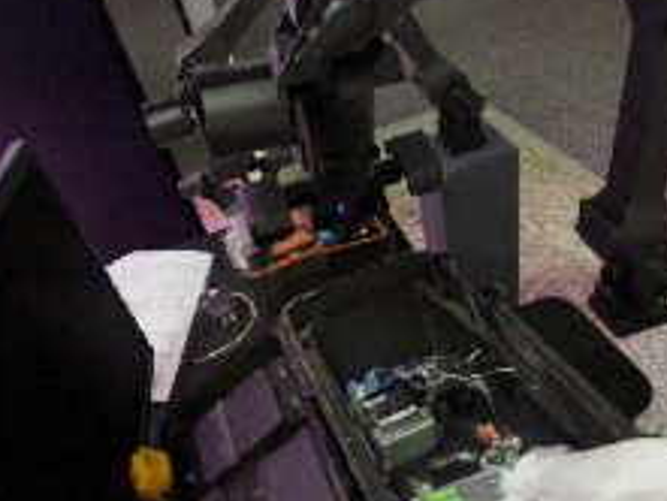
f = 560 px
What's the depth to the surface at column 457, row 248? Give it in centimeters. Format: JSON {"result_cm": 105.2}
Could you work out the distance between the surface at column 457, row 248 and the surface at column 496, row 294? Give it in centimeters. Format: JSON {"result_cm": 53.3}
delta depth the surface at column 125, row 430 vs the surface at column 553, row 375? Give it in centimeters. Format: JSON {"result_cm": 9.9}
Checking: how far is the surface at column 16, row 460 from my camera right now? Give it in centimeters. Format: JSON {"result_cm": 34.3}
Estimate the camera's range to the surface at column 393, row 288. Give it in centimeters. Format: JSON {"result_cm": 60.3}
